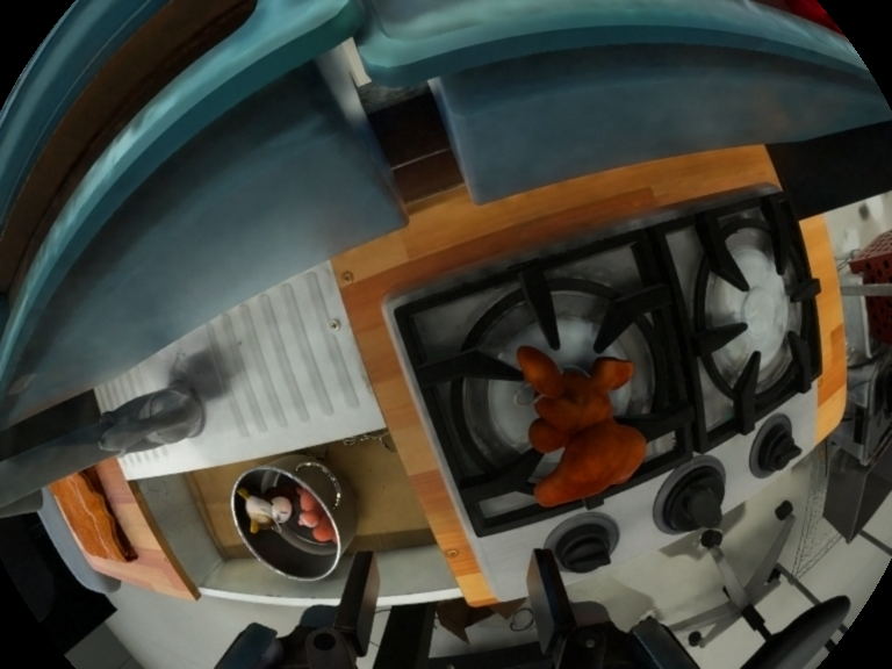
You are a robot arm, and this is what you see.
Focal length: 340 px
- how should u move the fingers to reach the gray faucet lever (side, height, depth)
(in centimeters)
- 15.7 cm to the left; 4.3 cm up; 3.9 cm forward
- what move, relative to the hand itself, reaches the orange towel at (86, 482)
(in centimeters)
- 42.6 cm to the left; 10.2 cm down; 8.3 cm forward
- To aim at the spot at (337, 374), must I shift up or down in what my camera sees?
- Up
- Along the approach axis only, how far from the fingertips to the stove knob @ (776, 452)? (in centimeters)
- Approx. 3.2 cm
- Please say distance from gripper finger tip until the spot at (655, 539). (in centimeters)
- Approx. 15.8 cm
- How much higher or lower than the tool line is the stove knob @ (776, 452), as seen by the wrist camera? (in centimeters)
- 0.4 cm up
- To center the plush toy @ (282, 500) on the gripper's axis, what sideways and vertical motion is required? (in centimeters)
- 15.8 cm to the left; 9.7 cm down
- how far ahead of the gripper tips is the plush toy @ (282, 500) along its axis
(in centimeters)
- Approx. 14.6 cm
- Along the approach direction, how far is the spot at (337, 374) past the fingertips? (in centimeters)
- Approx. 9.4 cm
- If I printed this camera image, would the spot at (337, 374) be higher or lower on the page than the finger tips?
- Higher
